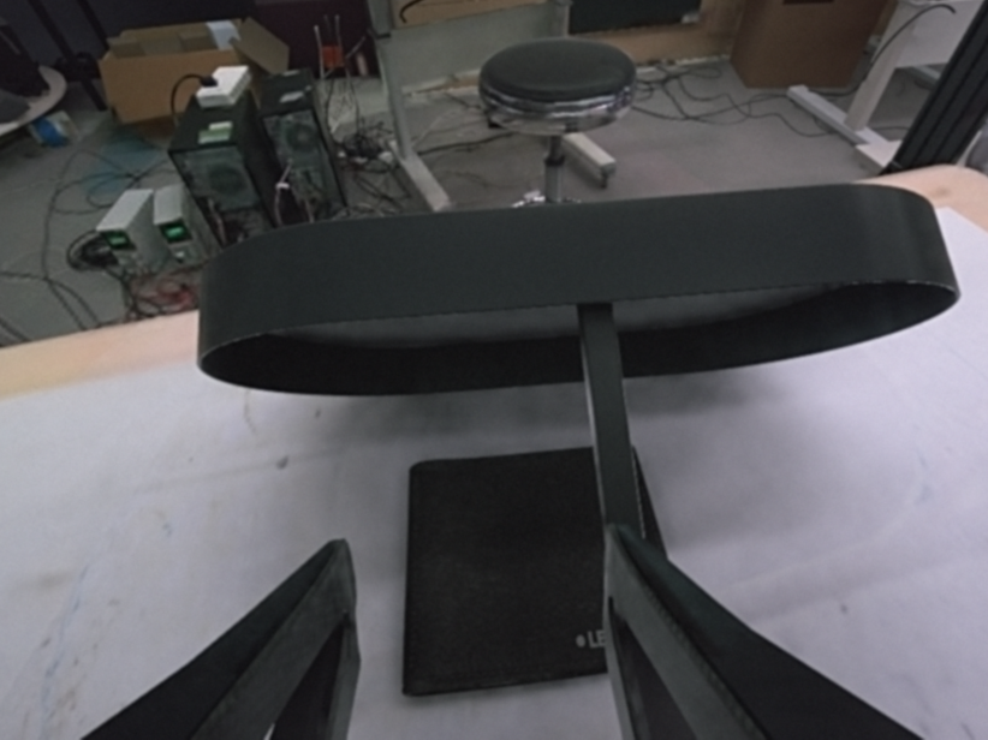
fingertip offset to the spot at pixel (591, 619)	right by 0.044 m, down by 0.103 m, forward by 0.067 m
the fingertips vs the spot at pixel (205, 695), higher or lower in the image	higher
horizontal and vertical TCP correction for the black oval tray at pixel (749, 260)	right by 0.081 m, up by 0.041 m
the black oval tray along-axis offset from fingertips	0.068 m
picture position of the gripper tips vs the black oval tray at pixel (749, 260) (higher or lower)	lower
